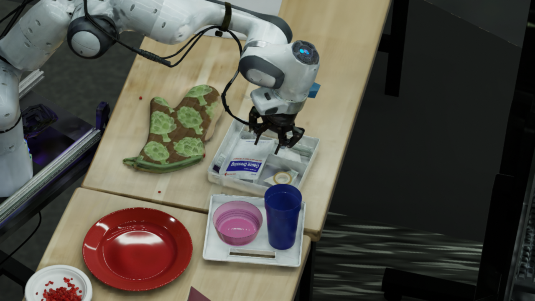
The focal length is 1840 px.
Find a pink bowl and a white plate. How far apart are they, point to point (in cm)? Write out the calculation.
Pink bowl: pixel (233, 226), depth ≈ 440.5 cm
White plate: pixel (57, 273), depth ≈ 427.8 cm
Gap in the image plane ≈ 42.2 cm
Depth gap = 440.5 − 427.8 = 12.7 cm
Distance = √(gap in the image plane² + depth gap²) = √(42.2² + 12.7²) = 44.1 cm
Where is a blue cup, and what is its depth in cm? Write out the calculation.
Location: (287, 201)
Opposite edges: (283, 183), (283, 249)
Size in pixels = 249 − 183 = 66 px
True size ≈ 16.3 cm
Distance = focal length × true size ÷ size in pixels = 1840 × 16.3 ÷ 66 = 454.4 cm
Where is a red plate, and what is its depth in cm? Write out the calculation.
Location: (113, 245)
Opposite edges: (82, 249), (192, 249)
Size in pixels = 192 − 82 = 110 px
True size ≈ 25.9 cm
Distance = focal length × true size ÷ size in pixels = 1840 × 25.9 ÷ 110 = 433.2 cm
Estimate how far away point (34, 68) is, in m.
4.316
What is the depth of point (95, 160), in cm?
455.6
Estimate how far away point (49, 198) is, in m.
4.666
